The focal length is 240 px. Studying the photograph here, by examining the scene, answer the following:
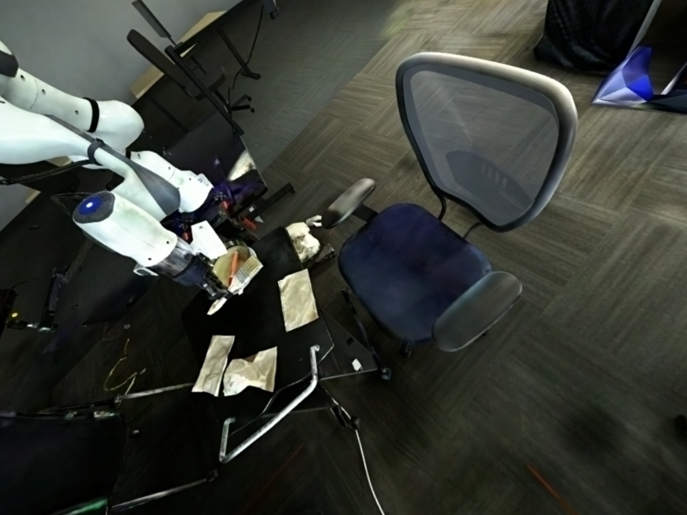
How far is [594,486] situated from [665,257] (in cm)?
91.8

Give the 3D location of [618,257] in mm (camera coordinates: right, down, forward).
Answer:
(1185, -1, 1029)

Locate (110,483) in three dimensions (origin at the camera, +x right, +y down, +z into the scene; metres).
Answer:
(-0.986, 0.956, 1.023)

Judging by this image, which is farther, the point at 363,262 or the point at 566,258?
the point at 566,258

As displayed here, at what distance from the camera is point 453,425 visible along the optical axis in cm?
100.8

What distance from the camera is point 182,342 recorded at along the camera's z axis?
1.85 metres

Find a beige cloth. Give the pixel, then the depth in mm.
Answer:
(255, 365), 668 mm

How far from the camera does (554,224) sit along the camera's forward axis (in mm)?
1181

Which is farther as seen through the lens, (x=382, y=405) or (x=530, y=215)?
(x=382, y=405)

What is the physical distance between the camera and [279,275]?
31.03 inches

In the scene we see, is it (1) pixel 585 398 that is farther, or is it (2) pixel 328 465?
(2) pixel 328 465

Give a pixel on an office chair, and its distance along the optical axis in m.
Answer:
(482,139), 0.624 m

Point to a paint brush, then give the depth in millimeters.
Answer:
(244, 275), 678 millimeters

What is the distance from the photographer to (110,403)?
1.25 metres

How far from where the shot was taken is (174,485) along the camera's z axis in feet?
4.54

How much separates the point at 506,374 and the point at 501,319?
0.23 metres

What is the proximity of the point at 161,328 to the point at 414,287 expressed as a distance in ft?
7.13

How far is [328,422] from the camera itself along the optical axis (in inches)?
47.40

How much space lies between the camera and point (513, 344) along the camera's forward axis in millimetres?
1044

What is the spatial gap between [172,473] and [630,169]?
2.94 m
